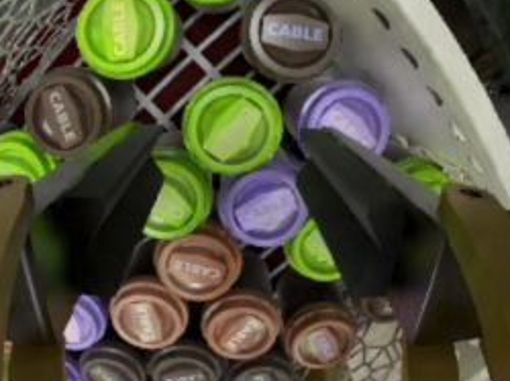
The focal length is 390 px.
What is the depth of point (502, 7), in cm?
72.5
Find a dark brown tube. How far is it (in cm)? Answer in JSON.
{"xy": [278, 37], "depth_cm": 16.9}
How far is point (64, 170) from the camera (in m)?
0.072
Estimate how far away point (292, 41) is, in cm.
17.0
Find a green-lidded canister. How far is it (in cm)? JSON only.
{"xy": [253, 129], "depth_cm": 18.6}
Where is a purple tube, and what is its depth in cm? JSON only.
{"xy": [270, 202], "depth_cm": 20.2}
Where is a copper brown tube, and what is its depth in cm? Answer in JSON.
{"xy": [194, 278], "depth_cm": 21.8}
